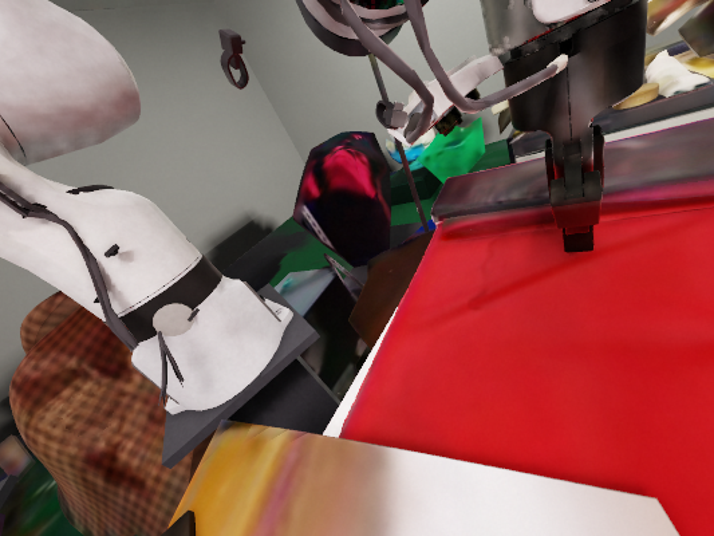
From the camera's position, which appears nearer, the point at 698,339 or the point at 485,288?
the point at 698,339

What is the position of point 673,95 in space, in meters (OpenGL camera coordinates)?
(0.536, 0.291, -0.429)

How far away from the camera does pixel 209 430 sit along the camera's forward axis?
0.964 feet

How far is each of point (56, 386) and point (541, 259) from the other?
1.020m

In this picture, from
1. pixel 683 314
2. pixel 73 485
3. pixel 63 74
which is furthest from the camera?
pixel 73 485

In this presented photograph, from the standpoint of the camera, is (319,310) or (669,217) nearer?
(669,217)

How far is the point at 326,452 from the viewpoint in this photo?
7.36 inches

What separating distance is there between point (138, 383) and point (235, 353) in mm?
594

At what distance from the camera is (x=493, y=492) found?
0.438ft

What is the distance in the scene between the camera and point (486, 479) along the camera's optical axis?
0.139 metres

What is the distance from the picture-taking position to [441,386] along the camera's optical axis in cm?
20.5

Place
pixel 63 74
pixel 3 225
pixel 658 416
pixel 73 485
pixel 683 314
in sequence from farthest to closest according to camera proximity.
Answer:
pixel 73 485, pixel 63 74, pixel 3 225, pixel 683 314, pixel 658 416

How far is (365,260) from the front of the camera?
112.4 centimetres

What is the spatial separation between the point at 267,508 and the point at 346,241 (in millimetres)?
962

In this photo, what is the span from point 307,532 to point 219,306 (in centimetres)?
22.3

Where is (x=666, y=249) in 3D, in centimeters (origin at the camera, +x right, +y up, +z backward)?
(25.4, 1.5, -20.8)

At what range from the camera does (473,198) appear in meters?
0.374

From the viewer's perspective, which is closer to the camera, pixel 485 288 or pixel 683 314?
pixel 683 314

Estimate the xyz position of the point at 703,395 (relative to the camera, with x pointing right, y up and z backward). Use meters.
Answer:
(0.186, -0.069, -0.135)

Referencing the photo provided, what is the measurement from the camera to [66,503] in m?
0.844

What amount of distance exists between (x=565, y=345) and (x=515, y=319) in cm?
4.0

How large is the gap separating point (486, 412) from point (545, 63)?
22.5 cm

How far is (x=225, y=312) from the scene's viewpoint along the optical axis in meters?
0.306
